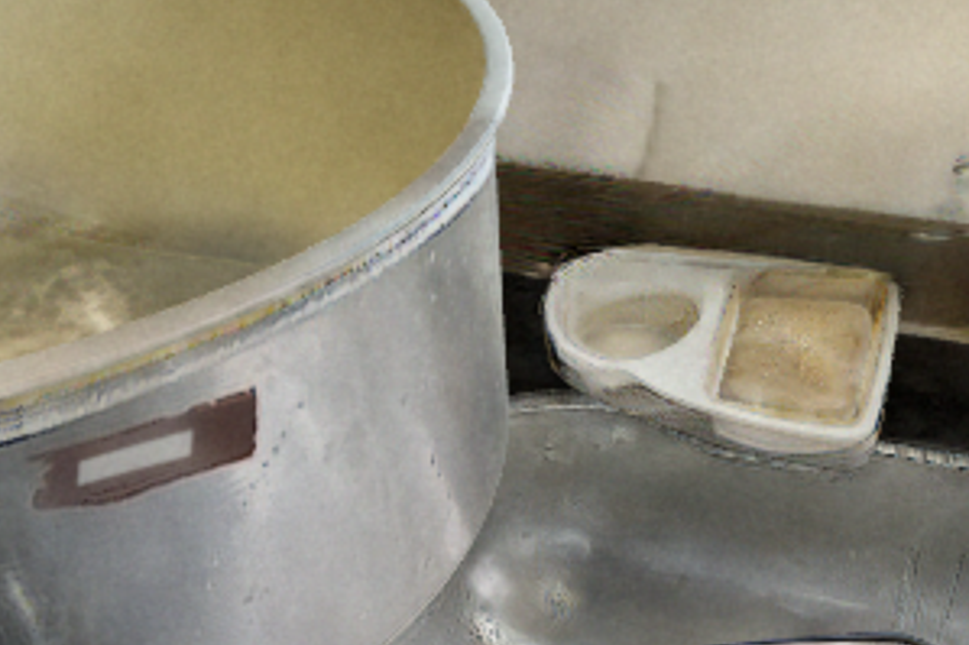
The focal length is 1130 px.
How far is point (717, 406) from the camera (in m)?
0.526
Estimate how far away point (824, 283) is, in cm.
59.8
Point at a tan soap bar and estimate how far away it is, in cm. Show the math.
Position in the image: (789, 335)
Edges: (733, 341), (864, 365)
Size in the image = sqrt((864 - 733)^2 + (365 - 341)^2) = 133 px
Actual size ≈ 6.6 cm
Distance = focal length * actual size / size in the image = 1130 * 6.6 / 133 = 56.1 cm
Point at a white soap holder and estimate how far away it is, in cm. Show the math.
Position in the image: (659, 303)
Edges: (545, 342), (887, 374)
Size in the image = sqrt((887 - 545)^2 + (374 - 342)^2) = 343 px
Actual size ≈ 16.9 cm
Distance = focal length * actual size / size in the image = 1130 * 16.9 / 343 = 55.7 cm
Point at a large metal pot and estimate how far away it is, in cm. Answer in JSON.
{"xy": [98, 500], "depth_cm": 28.4}
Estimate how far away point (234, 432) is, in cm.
29.8
